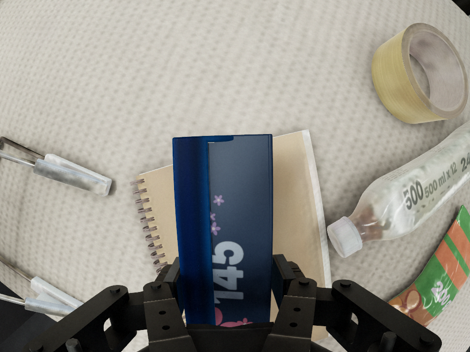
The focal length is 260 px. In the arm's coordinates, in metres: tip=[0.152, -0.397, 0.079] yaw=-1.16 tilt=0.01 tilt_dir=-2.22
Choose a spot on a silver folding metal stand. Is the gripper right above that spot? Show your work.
Silver folding metal stand: at (50, 167)
Where the gripper would land: (230, 264)
Error right in the picture ≈ -0.143 m
Error up in the picture ≈ 0.069 m
Picture right, in the arm's axes = (cos(yaw), sin(yaw)) = (cos(-1.16), sin(-1.16)) = (0.399, -0.917)
Picture up, in the arm's axes = (-sin(yaw), cos(yaw)) = (0.917, 0.399)
Move = error right × picture right + error up × picture up = -0.143 × (0.399, -0.917) + 0.069 × (0.917, 0.399) = (0.006, 0.159) m
Goal = tip + move = (0.152, -0.397) + (0.006, 0.159) = (0.158, -0.238) m
Length of the move = √(0.006² + 0.159²) = 0.159 m
Lined up (within 0.02 m)? 0.159 ≥ 0.02, so no
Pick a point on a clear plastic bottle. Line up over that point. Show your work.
Clear plastic bottle: at (454, 163)
Where the gripper would land: (230, 264)
Error right in the picture ≈ 0.202 m
Error up in the picture ≈ 0.068 m
Picture right, in the arm's axes = (cos(yaw), sin(yaw)) = (cos(-1.16), sin(-1.16)) = (0.399, -0.917)
Picture up, in the arm's axes = (-sin(yaw), cos(yaw)) = (0.917, 0.399)
Move = error right × picture right + error up × picture up = 0.202 × (0.399, -0.917) + 0.068 × (0.917, 0.399) = (0.143, -0.158) m
Goal = tip + move = (0.152, -0.397) + (0.143, -0.158) = (0.295, -0.555) m
Length of the move = √(0.143² + (-0.158)²) = 0.213 m
Lined up before moving (within 0.02 m)? 0.213 ≥ 0.02, so no
